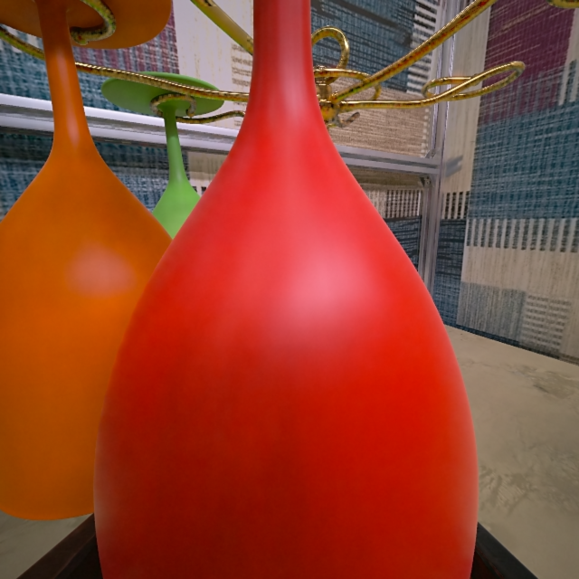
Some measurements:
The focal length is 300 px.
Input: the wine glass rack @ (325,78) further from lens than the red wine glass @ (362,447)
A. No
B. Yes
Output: B.
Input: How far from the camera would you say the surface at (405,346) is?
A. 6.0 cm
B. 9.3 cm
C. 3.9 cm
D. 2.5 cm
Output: C.
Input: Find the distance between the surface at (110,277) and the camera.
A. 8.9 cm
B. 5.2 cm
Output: A.
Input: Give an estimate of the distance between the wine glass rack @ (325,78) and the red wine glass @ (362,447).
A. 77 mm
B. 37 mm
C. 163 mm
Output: C.
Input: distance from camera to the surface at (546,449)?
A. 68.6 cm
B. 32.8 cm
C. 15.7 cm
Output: B.
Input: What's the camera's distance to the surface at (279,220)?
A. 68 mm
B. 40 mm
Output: B.
